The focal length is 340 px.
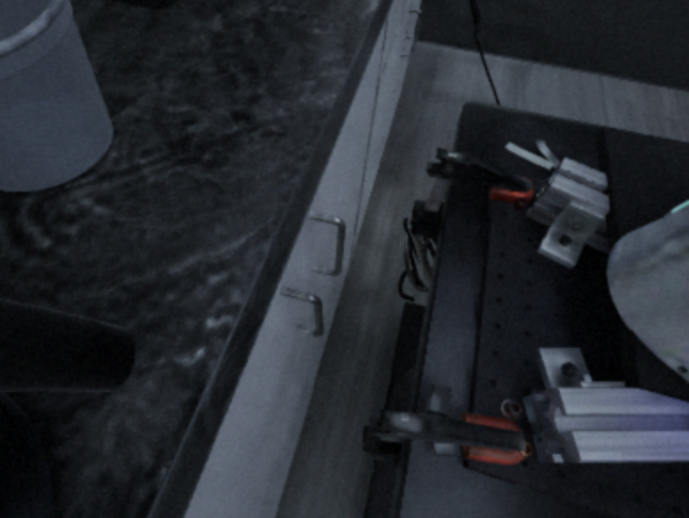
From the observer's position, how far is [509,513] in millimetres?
232

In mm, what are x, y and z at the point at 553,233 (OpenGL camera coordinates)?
(200, 20, -339)

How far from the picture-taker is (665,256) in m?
0.235

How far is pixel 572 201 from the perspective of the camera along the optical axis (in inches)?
12.69

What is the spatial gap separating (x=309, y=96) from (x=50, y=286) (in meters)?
0.205

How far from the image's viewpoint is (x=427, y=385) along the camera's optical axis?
27.5cm

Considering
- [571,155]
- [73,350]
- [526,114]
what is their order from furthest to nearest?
1. [526,114]
2. [571,155]
3. [73,350]

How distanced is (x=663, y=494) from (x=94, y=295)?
38.5cm

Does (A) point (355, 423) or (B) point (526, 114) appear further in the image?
(A) point (355, 423)

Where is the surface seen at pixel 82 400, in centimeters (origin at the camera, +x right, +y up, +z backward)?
(-11.5, -6.3, -13.8)

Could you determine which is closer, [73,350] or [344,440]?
[73,350]

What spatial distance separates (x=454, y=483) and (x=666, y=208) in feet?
0.965

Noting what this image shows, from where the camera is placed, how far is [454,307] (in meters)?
0.315

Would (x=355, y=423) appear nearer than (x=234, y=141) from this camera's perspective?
No

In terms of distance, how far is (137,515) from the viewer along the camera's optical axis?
118mm

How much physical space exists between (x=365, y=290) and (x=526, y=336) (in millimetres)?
855

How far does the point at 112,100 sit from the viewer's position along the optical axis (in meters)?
0.245

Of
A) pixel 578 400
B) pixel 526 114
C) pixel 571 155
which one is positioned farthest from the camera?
pixel 526 114

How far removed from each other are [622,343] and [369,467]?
2.617ft

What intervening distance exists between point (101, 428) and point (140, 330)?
4.4 cm

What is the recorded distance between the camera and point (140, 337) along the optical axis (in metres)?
0.155

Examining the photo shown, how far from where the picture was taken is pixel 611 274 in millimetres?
266

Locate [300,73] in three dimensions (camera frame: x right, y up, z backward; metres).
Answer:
(-0.036, 0.141, -0.275)
